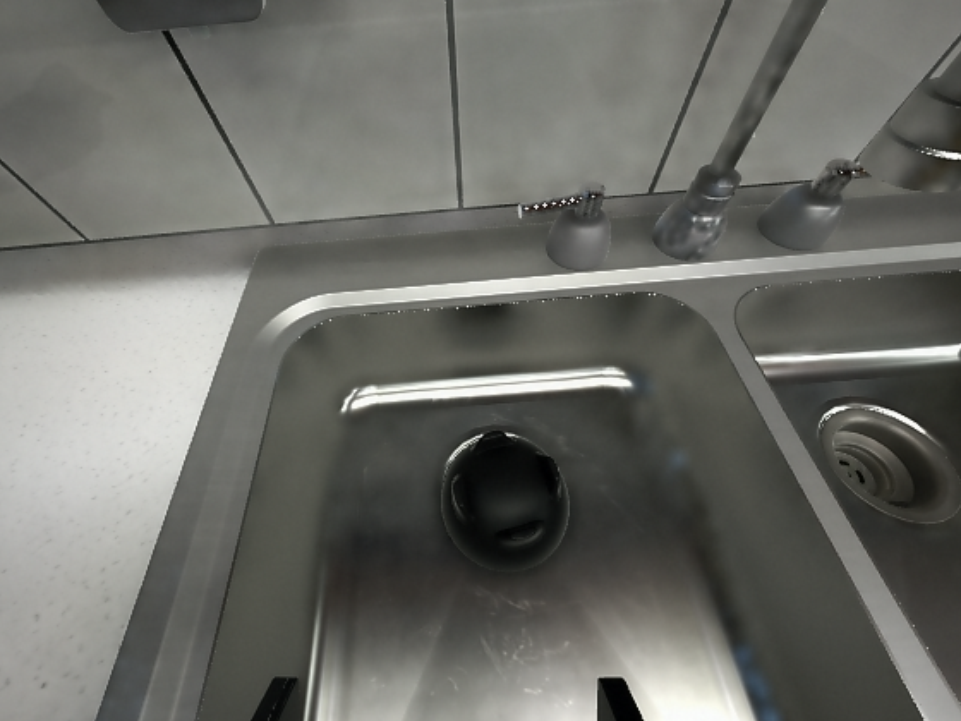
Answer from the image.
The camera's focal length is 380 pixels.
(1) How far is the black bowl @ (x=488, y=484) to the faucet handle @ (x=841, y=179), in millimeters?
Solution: 377 mm.
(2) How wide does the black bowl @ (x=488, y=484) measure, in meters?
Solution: 0.113 m.
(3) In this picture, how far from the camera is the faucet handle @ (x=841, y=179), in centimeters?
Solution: 30.2 cm.
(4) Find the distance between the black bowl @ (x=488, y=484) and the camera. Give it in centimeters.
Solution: 31.8 cm.
